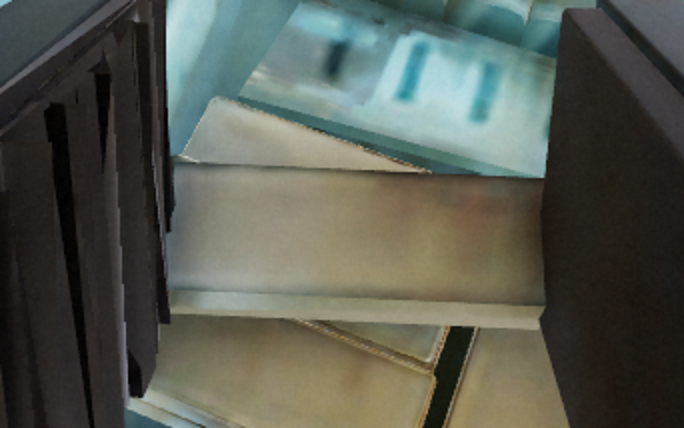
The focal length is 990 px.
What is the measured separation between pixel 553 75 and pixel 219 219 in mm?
58

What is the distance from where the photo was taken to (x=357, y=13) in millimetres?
130

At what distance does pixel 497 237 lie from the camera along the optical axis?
8.5 centimetres

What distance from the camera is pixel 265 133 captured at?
4.55 inches

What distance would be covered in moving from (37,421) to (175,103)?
0.076m

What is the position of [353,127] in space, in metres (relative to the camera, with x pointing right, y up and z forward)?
(0.001, 0.011, 0.123)

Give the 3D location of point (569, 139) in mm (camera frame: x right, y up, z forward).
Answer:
(17, 6, 75)

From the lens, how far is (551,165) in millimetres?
82

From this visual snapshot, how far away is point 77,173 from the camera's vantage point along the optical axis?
0.056 metres

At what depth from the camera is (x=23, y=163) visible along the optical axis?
0.048 meters

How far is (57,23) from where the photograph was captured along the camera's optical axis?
6.6 centimetres

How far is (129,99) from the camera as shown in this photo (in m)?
0.068

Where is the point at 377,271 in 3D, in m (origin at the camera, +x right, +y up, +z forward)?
(0.003, -0.005, 0.084)

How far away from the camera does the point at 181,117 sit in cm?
12.5
